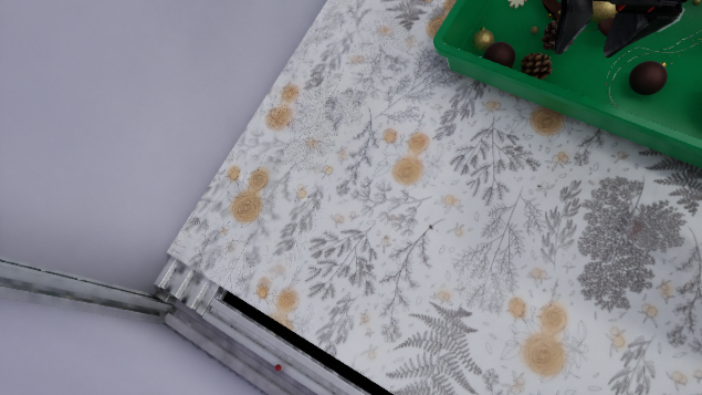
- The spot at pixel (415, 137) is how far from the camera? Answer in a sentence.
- I'd estimate 66.8 centimetres.
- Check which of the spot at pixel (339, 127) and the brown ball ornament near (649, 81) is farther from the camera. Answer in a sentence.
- The spot at pixel (339, 127) is further away.
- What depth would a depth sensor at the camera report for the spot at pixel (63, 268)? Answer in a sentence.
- It's about 55.8 centimetres away.
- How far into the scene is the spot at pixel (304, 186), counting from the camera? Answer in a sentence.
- The spot at pixel (304, 186) sits about 67.9 centimetres away.
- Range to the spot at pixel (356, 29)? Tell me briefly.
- 74.3 centimetres.
